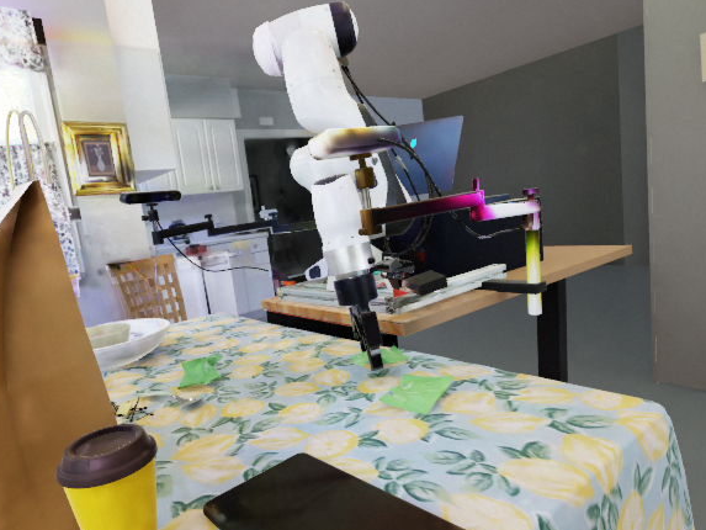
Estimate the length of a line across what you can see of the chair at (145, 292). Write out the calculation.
True size: about 27.3 cm
Endpoints: (119, 297), (179, 286)
Size in pixels = sqrt((179 - 119)^2 + (297 - 286)^2) = 61 px
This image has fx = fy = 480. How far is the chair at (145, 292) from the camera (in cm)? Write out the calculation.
Depth = focal length * true size / size in pixels = 480 * 27.3 / 61 = 214.8 cm
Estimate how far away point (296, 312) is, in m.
1.323
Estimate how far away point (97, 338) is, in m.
1.165
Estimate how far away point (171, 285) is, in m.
2.190
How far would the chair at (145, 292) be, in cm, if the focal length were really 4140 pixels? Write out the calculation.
Depth = focal length * true size / size in pixels = 4140 * 27.3 / 61 = 1852.8 cm
